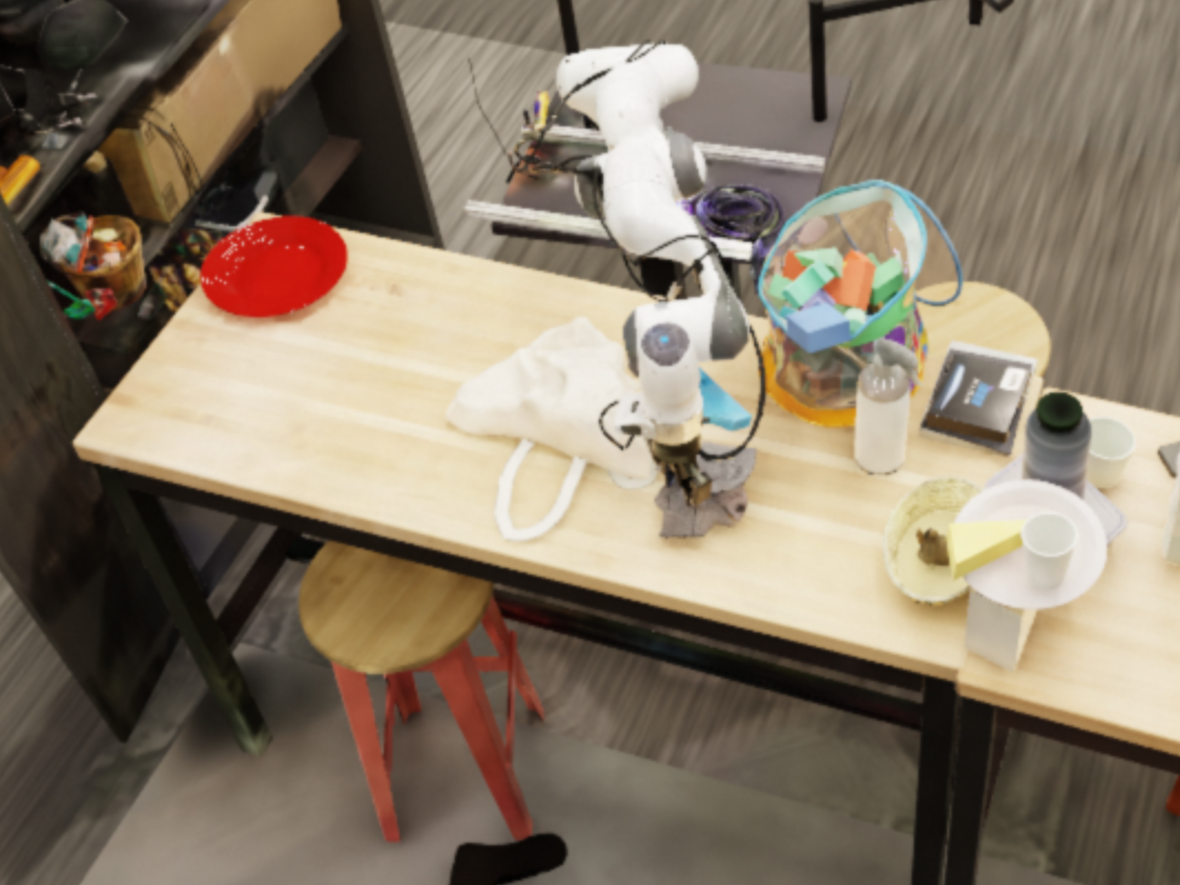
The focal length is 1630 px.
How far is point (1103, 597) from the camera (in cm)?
245.5
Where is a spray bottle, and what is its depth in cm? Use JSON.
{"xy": [875, 398], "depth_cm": 249.6}
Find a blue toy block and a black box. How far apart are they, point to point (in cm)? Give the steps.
Blue toy block: at (819, 331), depth ≈ 246.3 cm
Black box: at (974, 398), depth ≈ 267.4 cm
Offset across the image ≈ 28.0 cm
Depth offset = 267.4 - 246.3 = 21.1 cm
Straight-line distance = √(offset across the image² + depth offset²) = √(28.0² + 21.1²) = 35.1 cm
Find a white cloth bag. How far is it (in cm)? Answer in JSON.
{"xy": [562, 413], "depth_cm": 260.1}
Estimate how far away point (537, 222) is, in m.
3.17
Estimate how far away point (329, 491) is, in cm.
261.7
